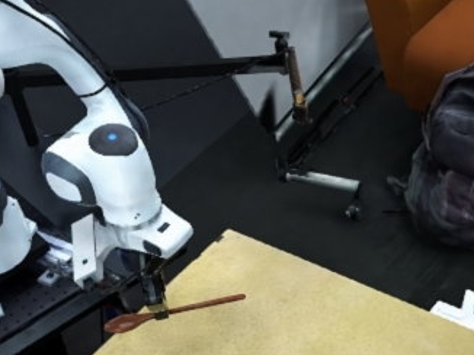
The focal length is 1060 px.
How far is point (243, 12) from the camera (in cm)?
320.8
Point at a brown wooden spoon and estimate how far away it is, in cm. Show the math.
Location: (134, 323)
Opposite edges: (104, 328), (155, 315)
Size in the image = √((155 − 104)² + (328 − 315)²) = 53 px
True size ≈ 8.4 cm
Distance = focal length × true size / size in the image = 1060 × 8.4 / 53 = 168.0 cm
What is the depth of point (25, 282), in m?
1.974
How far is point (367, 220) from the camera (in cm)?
309.2
